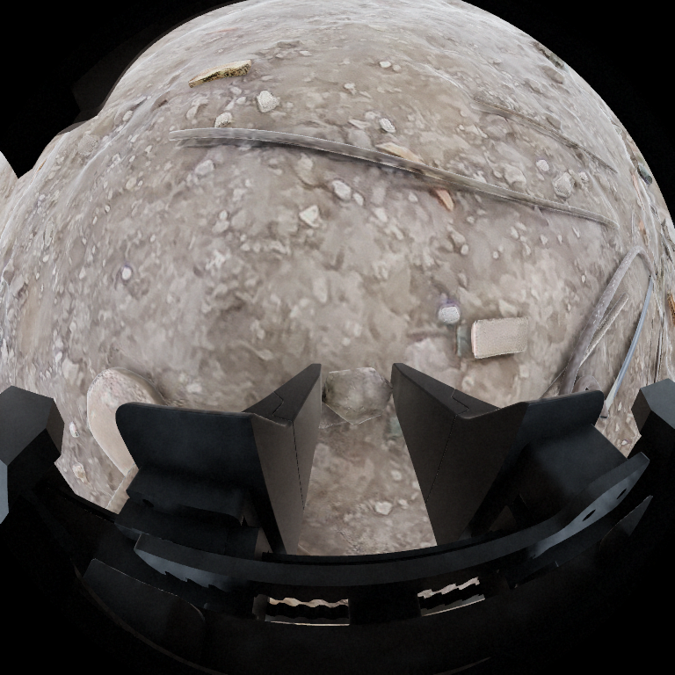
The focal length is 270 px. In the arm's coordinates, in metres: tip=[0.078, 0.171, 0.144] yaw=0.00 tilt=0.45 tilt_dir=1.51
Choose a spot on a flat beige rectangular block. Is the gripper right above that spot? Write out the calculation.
Flat beige rectangular block: at (513, 338)
Where the gripper would land: (343, 371)
Error right in the image: about 0.117 m
Error up in the image: about 0.019 m
Image right, in the arm's axes = (cos(yaw), sin(yaw)) = (cos(0.00), sin(0.00)) = (1.000, 0.000)
Image up, in the arm's axes = (-sin(yaw), cos(yaw)) = (0.000, 1.000)
Move = error right * image right + error up * image up = 0.117 * (1.000, 0.000) + 0.019 * (0.000, 1.000) = (0.117, 0.019) m
Goal = tip + move = (0.078, 0.171) + (0.117, 0.019) = (0.195, 0.190) m
Length of the move = sqrt(0.117^2 + 0.019^2) = 0.119 m
Lined up (within 0.02 m)? 0.119 >= 0.02, so no
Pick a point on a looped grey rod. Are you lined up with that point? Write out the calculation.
Looped grey rod: at (578, 356)
Where the gripper would land: (343, 371)
Error right in the image: about 0.182 m
Error up in the image: about 0.004 m
Image right, in the arm's axes = (cos(yaw), sin(yaw)) = (cos(0.00), sin(0.00)) = (1.000, 0.000)
Image up, in the arm's axes = (-sin(yaw), cos(yaw)) = (0.000, 1.000)
Move = error right * image right + error up * image up = 0.182 * (1.000, 0.000) + 0.004 * (0.000, 1.000) = (0.182, 0.004) m
Goal = tip + move = (0.078, 0.171) + (0.182, 0.004) = (0.260, 0.175) m
Length of the move = sqrt(0.182^2 + 0.004^2) = 0.182 m
Lined up (within 0.02 m)? 0.182 >= 0.02, so no
